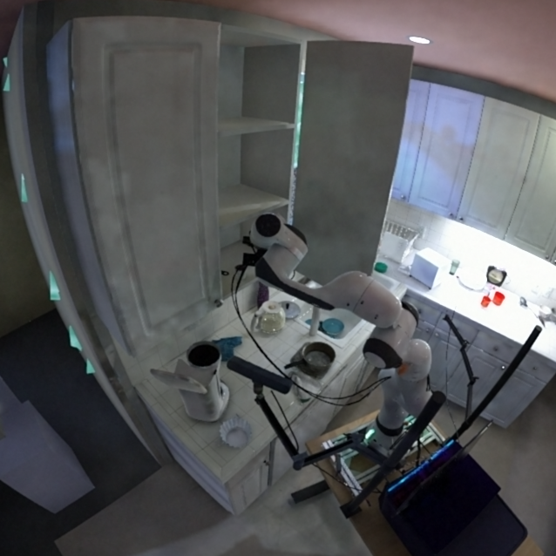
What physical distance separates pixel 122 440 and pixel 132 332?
5.435ft

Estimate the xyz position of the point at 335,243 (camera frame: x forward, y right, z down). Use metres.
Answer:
(1.125, 0.211, -0.125)

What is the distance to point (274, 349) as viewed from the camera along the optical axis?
159.7cm

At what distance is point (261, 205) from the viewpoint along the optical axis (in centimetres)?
114.0

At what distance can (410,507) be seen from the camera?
30.37 inches

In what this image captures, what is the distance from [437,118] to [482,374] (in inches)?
73.61

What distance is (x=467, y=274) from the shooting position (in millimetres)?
2121

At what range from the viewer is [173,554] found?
4.254ft

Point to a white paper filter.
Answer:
[237, 428]

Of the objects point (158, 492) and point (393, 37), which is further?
point (158, 492)

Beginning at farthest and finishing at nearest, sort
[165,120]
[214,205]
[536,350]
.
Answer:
[536,350], [214,205], [165,120]

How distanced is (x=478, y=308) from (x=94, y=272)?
226.2cm

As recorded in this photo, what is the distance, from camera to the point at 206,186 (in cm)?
83.6

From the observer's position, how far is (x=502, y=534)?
0.642 m

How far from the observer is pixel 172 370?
4.693ft

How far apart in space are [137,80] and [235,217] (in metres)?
0.571

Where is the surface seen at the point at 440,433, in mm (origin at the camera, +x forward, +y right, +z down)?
(1234, 767, 748)

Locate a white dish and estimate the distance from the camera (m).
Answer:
(470,275), 2.100 m

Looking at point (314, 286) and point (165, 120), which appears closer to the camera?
point (165, 120)
